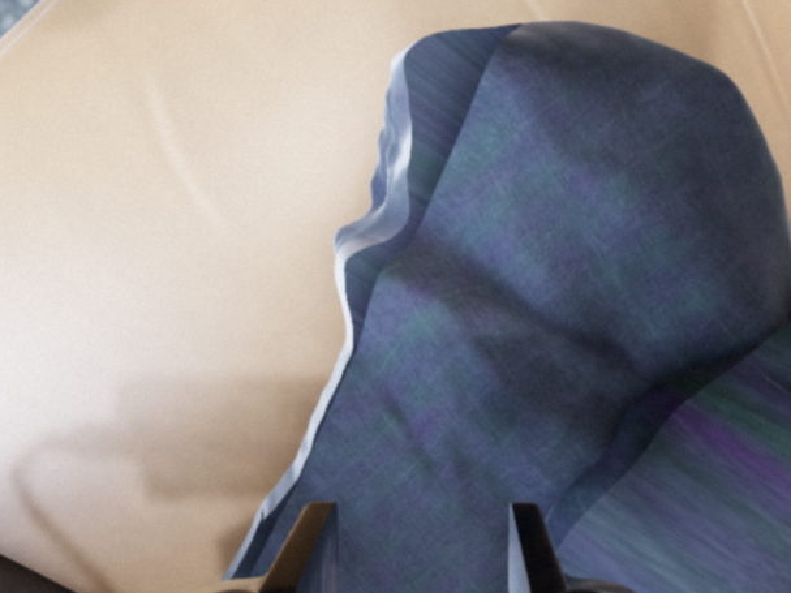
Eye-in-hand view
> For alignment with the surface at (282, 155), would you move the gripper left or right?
left
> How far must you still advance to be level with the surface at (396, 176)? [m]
around 0.043 m
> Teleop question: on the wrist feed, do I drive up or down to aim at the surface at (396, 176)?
up
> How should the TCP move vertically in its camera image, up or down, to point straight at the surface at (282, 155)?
up
